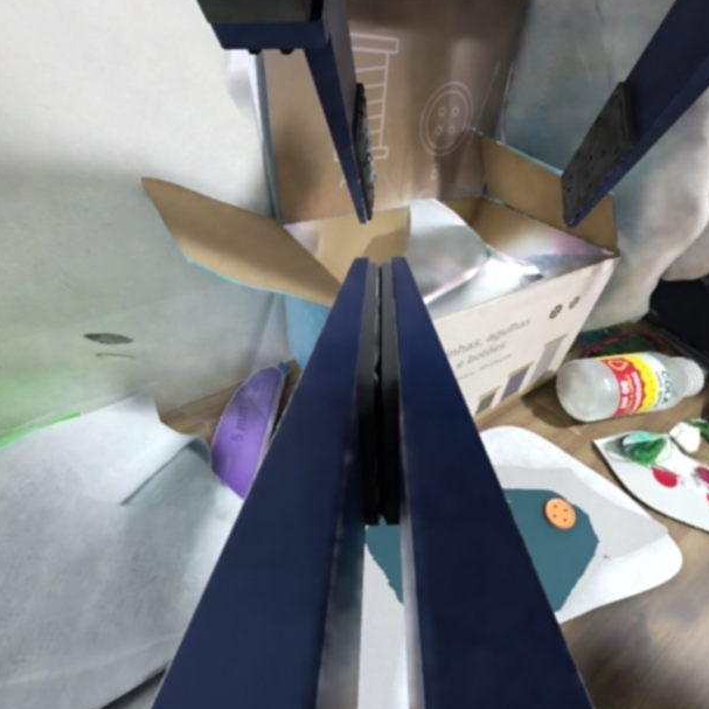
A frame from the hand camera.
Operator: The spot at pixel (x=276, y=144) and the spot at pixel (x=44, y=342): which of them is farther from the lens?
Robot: the spot at pixel (x=44, y=342)
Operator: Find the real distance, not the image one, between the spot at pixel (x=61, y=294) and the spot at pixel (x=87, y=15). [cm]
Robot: 11.6 cm
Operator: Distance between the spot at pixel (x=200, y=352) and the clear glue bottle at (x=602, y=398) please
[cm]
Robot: 24.4 cm
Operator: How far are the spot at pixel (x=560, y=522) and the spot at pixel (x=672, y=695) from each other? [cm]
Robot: 6.9 cm
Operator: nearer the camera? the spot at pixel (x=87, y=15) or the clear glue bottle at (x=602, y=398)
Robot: the spot at pixel (x=87, y=15)
